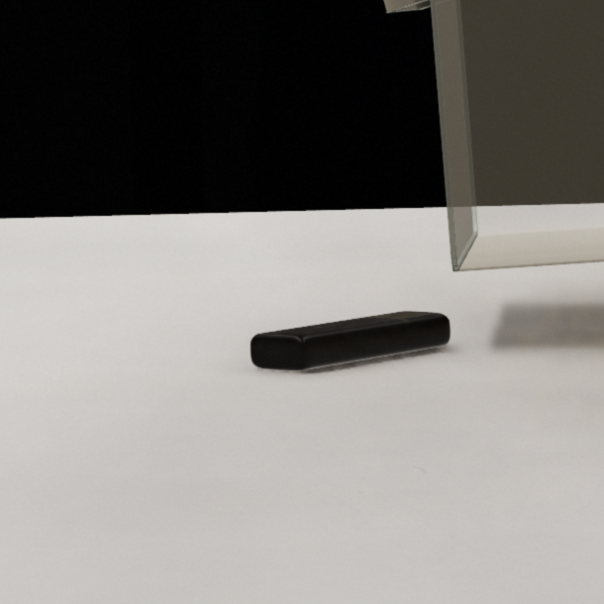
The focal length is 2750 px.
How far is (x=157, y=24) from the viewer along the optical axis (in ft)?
6.62

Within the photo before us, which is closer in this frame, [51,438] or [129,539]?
[129,539]

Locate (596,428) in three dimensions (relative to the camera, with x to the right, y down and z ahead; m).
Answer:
(0.061, 0.026, 0.574)

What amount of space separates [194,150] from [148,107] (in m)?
0.06

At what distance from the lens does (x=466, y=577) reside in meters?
0.43

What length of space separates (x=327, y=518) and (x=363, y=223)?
0.62 metres

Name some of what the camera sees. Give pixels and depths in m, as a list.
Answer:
- black usb flash drive [345, 333]: 0.676 m

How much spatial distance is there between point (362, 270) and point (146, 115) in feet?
3.75

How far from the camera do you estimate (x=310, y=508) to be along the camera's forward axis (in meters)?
0.49

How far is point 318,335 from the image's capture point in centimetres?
67.0

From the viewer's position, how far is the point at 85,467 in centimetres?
53.6

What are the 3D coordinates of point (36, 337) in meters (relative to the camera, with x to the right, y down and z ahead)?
(-0.072, 0.010, 0.746)

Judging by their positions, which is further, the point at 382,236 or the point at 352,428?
the point at 382,236

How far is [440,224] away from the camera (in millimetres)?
1083

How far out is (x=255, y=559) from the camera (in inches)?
17.48

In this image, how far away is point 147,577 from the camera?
43.1 cm

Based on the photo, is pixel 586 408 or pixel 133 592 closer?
pixel 133 592

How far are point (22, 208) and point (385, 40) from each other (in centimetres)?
29.9
